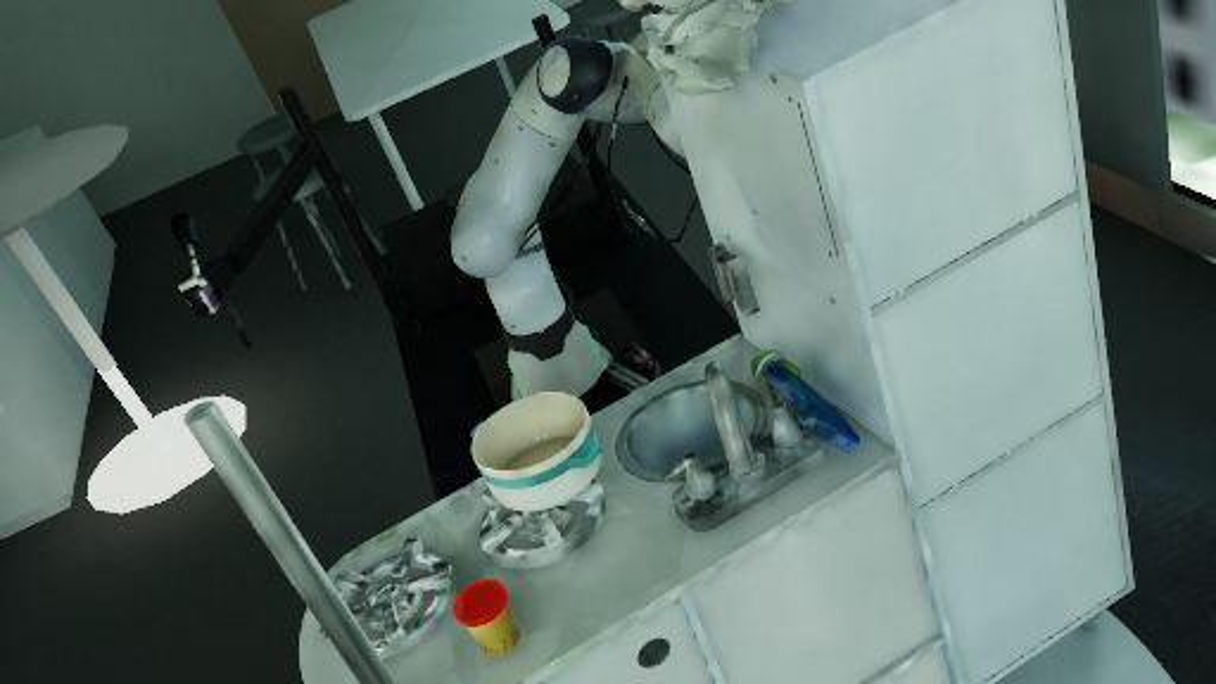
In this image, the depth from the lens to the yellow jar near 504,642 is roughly 101 centimetres.
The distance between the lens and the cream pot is 122 centimetres.
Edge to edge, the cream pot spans 12 centimetres.
